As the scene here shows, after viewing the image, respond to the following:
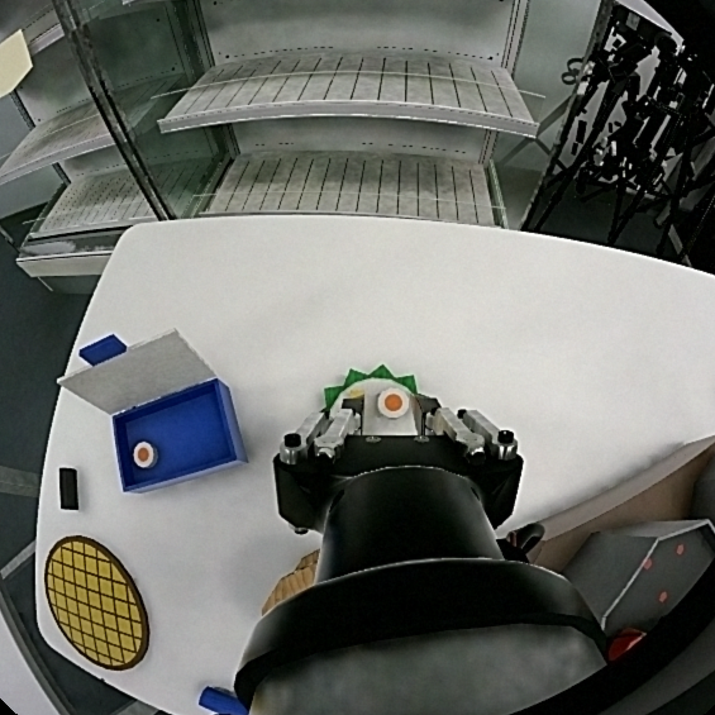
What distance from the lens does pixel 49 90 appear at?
0.695 meters

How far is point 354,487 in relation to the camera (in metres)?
0.092

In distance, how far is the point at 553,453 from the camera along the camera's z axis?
28.9cm

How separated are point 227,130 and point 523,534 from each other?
1.342 metres

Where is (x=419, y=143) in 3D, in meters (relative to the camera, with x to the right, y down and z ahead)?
(0.209, -0.716, 1.013)

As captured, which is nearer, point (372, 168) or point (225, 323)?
point (225, 323)

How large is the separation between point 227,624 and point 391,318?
33.9 centimetres

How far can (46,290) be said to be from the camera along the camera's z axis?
1288 mm

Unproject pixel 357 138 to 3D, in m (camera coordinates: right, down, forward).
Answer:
(-0.001, -0.736, 1.023)

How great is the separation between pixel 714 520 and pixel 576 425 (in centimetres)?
17.2

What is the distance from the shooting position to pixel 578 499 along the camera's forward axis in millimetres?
270

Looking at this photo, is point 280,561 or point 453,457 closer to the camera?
point 453,457

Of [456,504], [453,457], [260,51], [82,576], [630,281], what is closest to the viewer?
[456,504]

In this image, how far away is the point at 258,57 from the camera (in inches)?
29.43

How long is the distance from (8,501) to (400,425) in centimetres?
179.2

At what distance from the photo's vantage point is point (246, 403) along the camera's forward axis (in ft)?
1.045

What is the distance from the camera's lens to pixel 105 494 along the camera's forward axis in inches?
11.16
